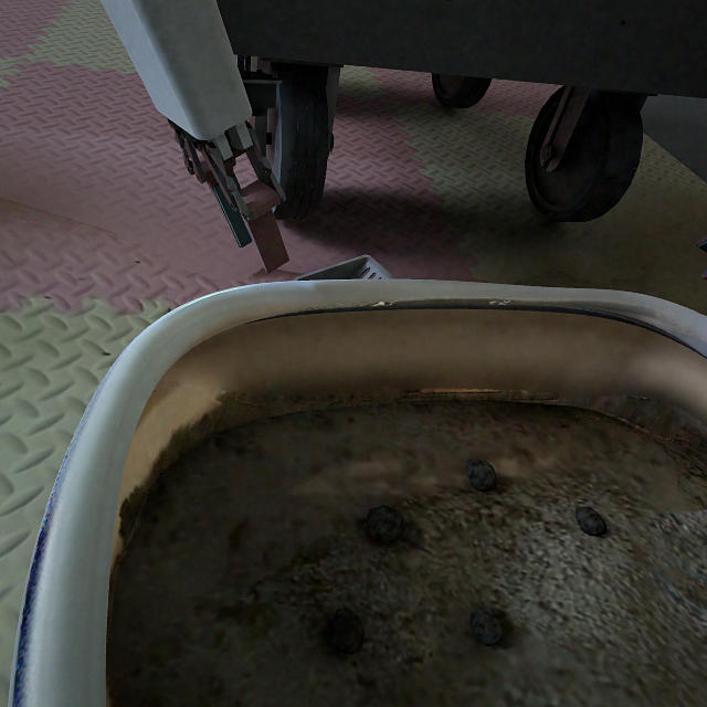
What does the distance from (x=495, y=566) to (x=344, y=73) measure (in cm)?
96.7

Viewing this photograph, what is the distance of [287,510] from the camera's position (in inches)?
14.04

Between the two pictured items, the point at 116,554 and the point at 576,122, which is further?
the point at 576,122

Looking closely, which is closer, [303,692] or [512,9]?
[303,692]

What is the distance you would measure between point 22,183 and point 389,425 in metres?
0.491

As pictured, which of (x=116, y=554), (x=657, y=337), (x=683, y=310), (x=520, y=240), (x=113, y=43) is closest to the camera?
(x=116, y=554)

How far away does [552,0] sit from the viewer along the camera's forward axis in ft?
1.484

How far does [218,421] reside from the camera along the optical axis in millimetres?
382

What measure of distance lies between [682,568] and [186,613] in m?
0.313

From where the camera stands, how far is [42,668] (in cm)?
17.1

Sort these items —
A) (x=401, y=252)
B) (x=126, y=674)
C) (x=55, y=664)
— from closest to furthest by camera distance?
(x=55, y=664) → (x=126, y=674) → (x=401, y=252)

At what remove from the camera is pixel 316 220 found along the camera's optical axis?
2.099 ft

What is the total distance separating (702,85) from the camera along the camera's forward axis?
0.547m

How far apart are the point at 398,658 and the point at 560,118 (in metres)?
0.600

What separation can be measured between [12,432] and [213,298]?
18.8 centimetres

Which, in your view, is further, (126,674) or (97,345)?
(97,345)

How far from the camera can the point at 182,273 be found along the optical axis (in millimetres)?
530

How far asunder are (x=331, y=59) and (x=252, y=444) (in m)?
0.312

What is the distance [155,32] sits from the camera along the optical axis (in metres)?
0.285

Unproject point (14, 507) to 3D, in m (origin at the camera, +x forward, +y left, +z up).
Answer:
(0.339, 0.210, -0.096)

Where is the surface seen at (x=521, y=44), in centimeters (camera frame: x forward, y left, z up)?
(47.2, -14.6, 26.7)

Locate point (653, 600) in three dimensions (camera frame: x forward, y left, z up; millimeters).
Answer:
(335, -185, -152)

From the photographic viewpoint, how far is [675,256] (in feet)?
2.358
